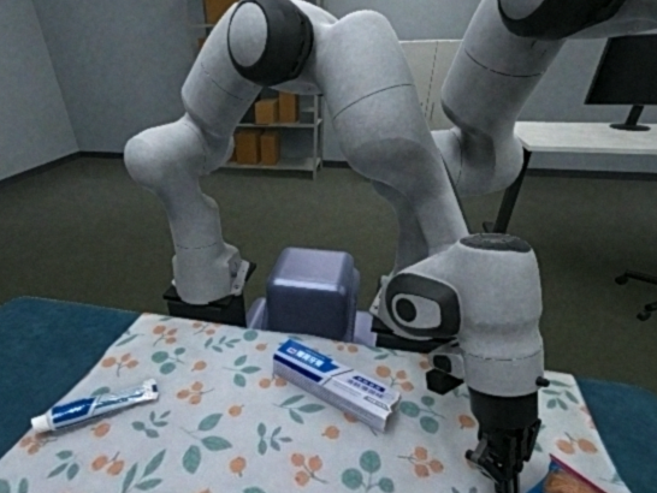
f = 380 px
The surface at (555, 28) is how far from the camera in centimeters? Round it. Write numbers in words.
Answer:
Thirty-seven centimetres
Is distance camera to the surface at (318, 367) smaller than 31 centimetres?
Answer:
No
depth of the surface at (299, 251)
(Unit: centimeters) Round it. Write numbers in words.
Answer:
One hundred five centimetres
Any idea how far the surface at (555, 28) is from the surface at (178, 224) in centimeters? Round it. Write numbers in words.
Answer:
Sixty-six centimetres
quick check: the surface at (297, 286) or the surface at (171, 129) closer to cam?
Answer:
The surface at (171, 129)
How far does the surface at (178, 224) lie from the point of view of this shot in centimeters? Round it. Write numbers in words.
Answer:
Seventy-seven centimetres
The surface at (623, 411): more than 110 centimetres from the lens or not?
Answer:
No
